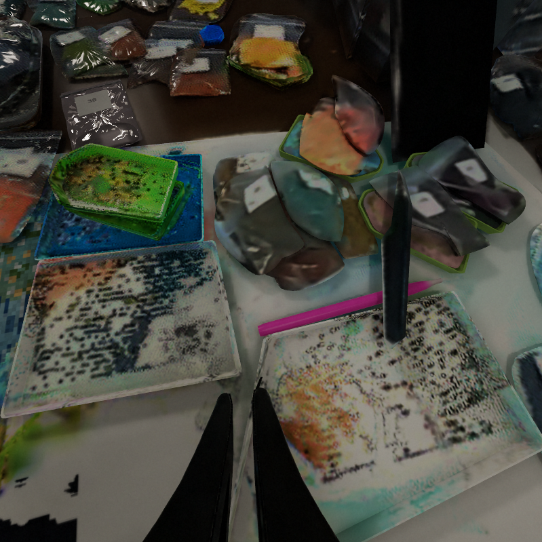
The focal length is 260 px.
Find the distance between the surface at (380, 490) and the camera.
about 14.4cm
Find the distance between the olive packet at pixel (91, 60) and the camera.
about 21.7cm
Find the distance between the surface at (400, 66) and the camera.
about 18.6cm
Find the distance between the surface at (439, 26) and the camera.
about 18.3cm
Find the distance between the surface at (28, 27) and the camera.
about 21.5cm
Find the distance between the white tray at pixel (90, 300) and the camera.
about 15.8cm
